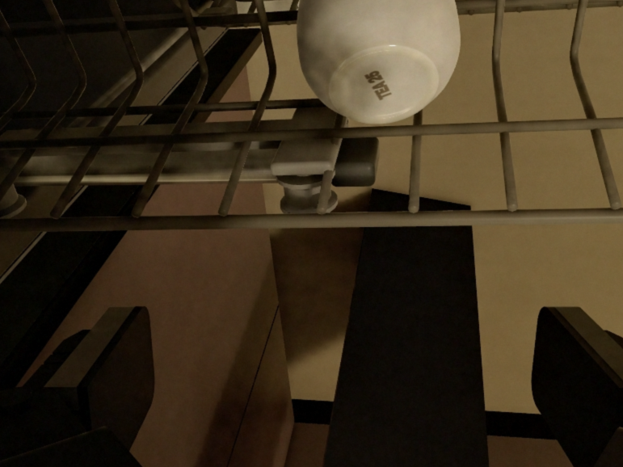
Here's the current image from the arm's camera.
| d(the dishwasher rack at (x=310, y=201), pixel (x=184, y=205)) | 35 centimetres |
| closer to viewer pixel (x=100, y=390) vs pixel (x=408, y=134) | pixel (x=100, y=390) |
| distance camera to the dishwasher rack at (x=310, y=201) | 28 centimetres |
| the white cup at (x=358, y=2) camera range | 25 centimetres |
